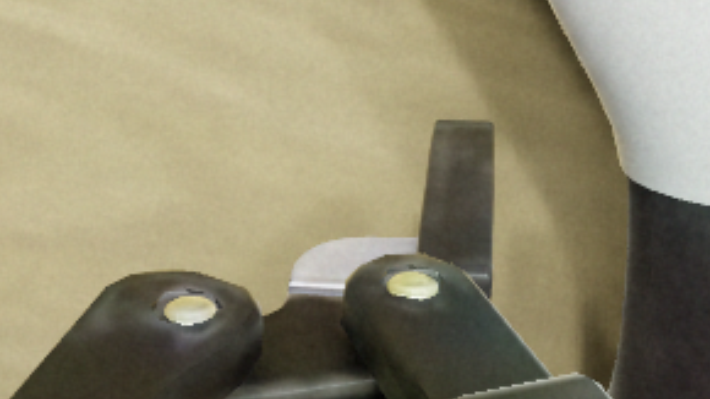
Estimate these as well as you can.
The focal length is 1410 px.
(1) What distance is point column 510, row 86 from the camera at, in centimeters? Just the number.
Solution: 18.4
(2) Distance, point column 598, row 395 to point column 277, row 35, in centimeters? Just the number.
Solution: 9.6
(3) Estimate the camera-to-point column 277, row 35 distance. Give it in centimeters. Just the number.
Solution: 18.5
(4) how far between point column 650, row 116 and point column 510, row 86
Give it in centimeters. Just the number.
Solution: 3.6
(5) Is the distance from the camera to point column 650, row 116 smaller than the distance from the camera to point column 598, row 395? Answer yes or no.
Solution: No
